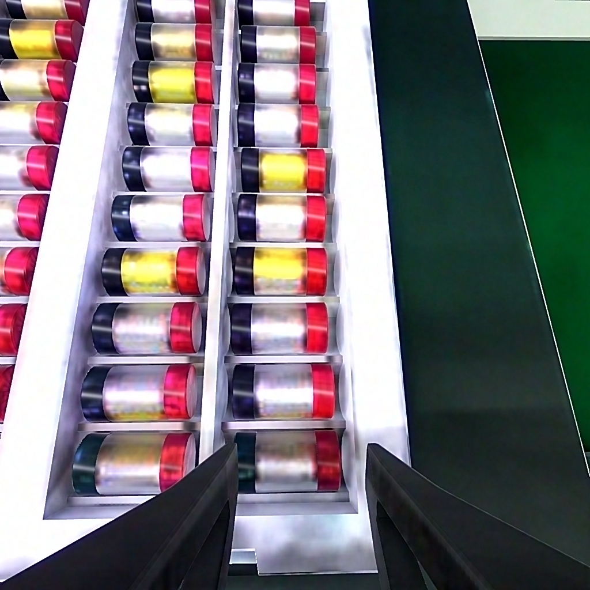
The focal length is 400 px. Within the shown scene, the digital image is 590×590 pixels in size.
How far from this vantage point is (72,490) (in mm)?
132

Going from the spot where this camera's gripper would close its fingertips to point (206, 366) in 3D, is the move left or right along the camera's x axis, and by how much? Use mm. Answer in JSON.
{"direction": "left", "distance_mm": 31}

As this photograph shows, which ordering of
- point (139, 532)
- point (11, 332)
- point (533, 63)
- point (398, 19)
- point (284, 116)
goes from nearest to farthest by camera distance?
point (139, 532) < point (11, 332) < point (284, 116) < point (398, 19) < point (533, 63)

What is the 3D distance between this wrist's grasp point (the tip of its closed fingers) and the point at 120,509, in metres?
0.062

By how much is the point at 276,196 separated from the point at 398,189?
6.1 centimetres

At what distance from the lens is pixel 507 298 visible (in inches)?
6.67

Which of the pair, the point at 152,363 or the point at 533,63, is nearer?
the point at 152,363

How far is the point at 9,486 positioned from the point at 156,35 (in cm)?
18.3

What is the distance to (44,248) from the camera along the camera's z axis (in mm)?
143

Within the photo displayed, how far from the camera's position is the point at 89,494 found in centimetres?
12.6

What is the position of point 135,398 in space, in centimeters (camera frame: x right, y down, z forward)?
(-5.2, 3.4, 13.0)

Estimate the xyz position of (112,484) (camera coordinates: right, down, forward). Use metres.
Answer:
(-0.056, 0.058, 0.124)

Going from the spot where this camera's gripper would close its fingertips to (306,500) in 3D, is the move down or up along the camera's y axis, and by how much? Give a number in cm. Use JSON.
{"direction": "down", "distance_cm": 2.1}

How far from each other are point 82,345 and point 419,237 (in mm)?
140

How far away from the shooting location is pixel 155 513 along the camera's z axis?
6.4cm

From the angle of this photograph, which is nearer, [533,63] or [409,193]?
[409,193]

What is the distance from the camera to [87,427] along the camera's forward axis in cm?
13.6

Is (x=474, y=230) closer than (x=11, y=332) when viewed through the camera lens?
No

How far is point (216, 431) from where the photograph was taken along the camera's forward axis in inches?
5.13

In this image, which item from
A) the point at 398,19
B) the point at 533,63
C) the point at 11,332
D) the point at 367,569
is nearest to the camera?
the point at 367,569

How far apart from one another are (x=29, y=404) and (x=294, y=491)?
0.088m

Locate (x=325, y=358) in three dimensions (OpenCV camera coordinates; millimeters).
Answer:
(11, 23, 146)

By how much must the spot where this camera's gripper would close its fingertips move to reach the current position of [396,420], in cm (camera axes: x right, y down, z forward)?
(3.0, -0.6, 1.8)

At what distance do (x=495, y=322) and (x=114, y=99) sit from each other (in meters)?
0.182

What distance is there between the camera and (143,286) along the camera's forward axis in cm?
14.6

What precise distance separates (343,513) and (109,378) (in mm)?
85

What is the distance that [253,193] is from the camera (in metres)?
0.159
